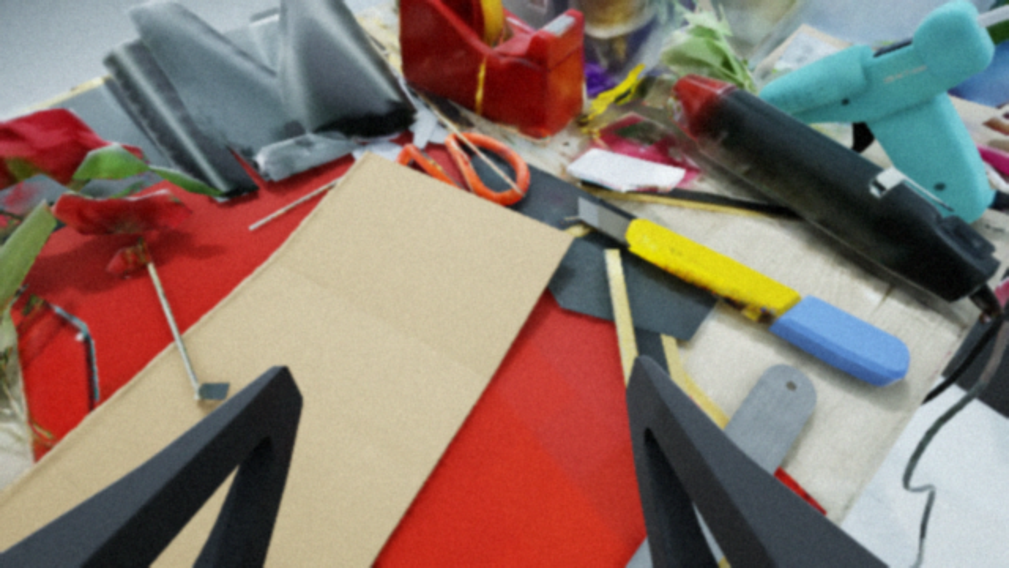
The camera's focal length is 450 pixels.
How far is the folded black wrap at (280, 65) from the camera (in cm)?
38.9
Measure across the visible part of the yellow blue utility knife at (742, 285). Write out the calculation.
True size ≈ 2.6 cm
Edges: (732, 307), (751, 268)
Apparent size = √((751 − 732)² + (307 − 268)²) = 43 px
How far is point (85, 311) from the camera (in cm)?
27.0
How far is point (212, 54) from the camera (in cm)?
41.2
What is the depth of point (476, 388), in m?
0.24
